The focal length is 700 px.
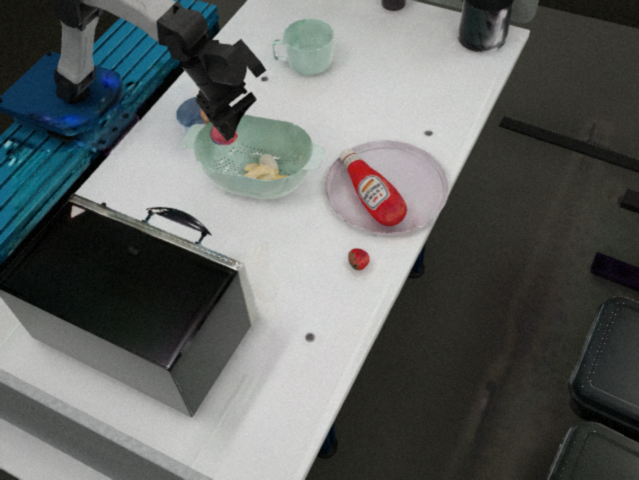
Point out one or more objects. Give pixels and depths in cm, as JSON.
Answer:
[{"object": "green strainer", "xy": [275, 140], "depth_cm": 160.2}, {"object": "green mug", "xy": [307, 41], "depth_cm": 183.4}, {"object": "toaster oven", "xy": [133, 295], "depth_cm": 117.7}]

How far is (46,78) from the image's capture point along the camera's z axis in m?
1.692

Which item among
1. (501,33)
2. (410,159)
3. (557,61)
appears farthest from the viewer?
(557,61)

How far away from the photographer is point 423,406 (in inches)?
73.30

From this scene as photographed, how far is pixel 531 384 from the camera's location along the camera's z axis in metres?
1.884

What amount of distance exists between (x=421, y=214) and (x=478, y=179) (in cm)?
87.8

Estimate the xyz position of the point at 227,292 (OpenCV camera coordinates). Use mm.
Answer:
(-156, 89, 1187)

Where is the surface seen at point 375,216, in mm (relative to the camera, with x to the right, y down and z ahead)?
(117, -49, 1449)

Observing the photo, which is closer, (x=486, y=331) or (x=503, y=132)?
(x=486, y=331)

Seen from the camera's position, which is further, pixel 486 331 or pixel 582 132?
pixel 582 132

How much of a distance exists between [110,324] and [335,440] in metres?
0.856

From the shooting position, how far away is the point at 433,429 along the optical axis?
1824 millimetres

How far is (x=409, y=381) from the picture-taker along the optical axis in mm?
1906

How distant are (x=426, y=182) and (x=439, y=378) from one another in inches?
24.40

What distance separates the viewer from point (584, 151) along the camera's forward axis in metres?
2.348

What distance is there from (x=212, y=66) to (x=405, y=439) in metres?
1.072

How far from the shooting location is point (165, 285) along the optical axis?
118.6 cm

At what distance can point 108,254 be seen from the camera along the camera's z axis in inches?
48.41
